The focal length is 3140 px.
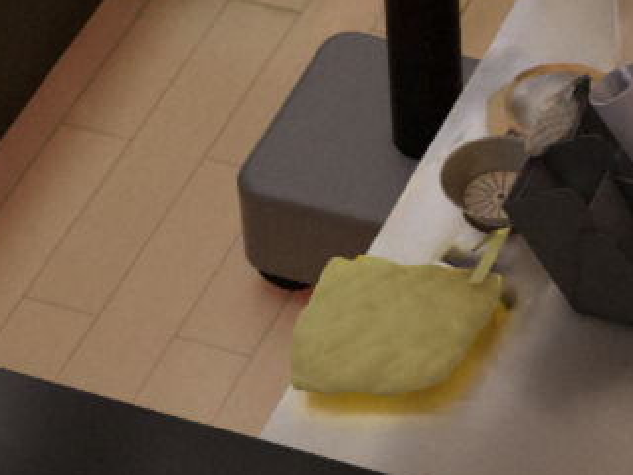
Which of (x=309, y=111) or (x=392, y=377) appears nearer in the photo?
(x=392, y=377)

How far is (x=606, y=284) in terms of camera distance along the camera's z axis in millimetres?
4418

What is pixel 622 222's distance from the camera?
444.3 cm

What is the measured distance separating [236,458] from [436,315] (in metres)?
0.422

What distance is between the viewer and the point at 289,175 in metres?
5.576

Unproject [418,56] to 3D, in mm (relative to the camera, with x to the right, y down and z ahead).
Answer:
(175, -312, 5415)

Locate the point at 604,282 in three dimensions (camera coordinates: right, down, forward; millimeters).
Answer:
(405, 63, 4417)

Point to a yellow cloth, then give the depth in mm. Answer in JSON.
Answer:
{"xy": [420, 321], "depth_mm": 4397}

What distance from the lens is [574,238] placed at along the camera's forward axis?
4.392 meters

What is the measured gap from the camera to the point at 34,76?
6.170m

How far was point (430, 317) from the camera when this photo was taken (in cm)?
440.4

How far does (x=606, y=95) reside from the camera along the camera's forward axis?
4455mm

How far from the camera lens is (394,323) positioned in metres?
4.395

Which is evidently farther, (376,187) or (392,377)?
(376,187)

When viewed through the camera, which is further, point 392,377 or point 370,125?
point 370,125

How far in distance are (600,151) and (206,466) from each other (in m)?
0.747

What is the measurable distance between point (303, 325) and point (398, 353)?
0.491ft

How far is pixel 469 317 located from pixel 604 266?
0.202m
